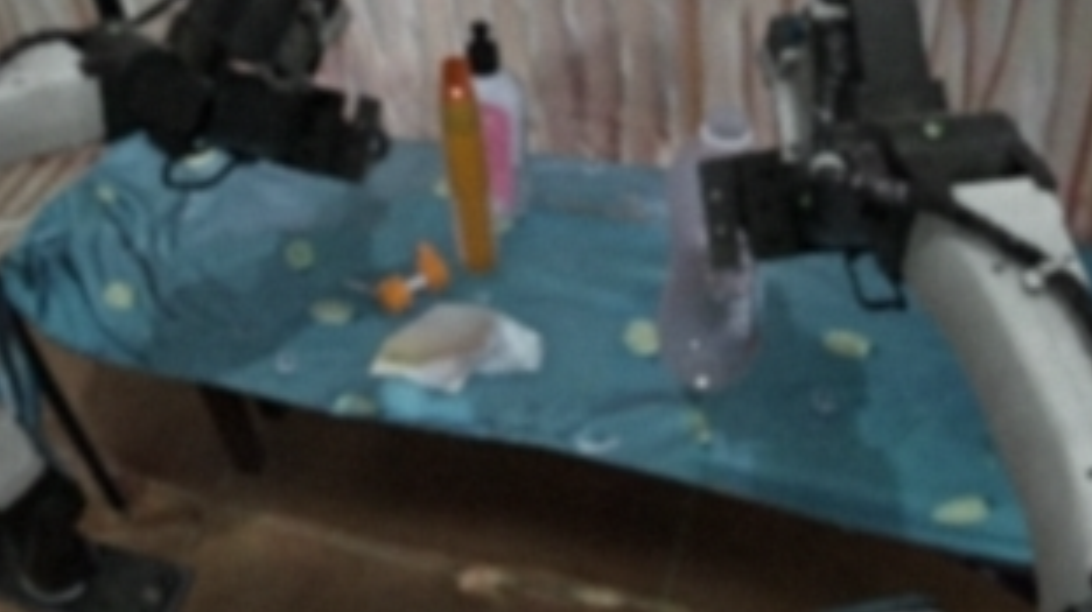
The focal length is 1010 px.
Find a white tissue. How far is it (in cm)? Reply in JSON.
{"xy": [446, 330], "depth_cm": 94.2}
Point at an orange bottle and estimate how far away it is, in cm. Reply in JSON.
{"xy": [453, 96], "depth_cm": 87.1}
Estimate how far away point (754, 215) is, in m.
0.562
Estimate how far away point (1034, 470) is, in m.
0.301
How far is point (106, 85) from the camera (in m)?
0.578
